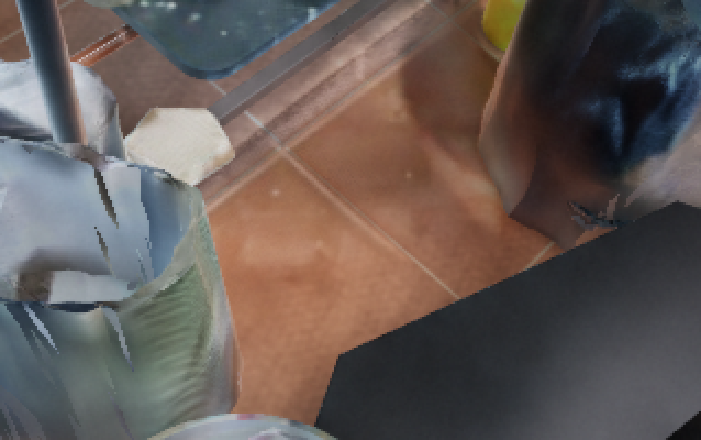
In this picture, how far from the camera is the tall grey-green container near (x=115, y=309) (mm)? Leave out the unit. 777
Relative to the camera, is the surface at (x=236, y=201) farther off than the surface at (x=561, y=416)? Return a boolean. True
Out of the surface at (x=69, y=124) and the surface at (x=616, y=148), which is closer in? surface at (x=69, y=124)
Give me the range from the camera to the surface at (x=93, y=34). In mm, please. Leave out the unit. 1535
